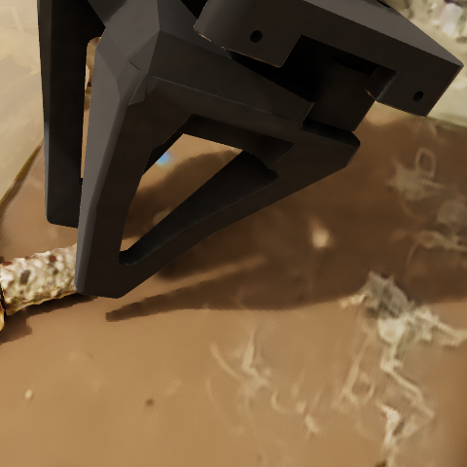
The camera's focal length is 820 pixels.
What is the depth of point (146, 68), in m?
0.163
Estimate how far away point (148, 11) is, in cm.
16.6
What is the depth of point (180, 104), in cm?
17.0
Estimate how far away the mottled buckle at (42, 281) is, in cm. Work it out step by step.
Actual span ~ 1.4 cm
Opposite edges: (33, 254), (48, 299)
Span in pixels = sqrt((48 - 33)**2 + (299 - 254)**2) = 47 px
Depth = focal length * actual span / span in pixels = 820 * 1.4 / 47 = 24.4 cm
